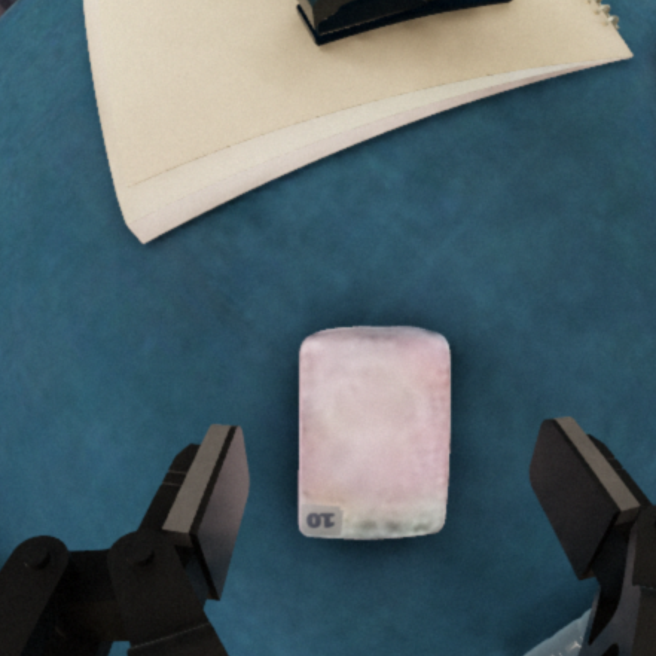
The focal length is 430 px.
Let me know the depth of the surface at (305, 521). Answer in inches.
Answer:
5.7 inches.
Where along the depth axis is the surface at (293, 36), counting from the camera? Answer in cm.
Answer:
17.7 centimetres.
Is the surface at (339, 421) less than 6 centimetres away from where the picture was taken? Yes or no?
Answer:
No.
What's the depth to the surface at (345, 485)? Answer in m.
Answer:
0.144 metres.
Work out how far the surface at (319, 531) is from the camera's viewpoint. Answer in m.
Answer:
0.144 metres.
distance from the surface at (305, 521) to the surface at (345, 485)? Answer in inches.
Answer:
0.8 inches.
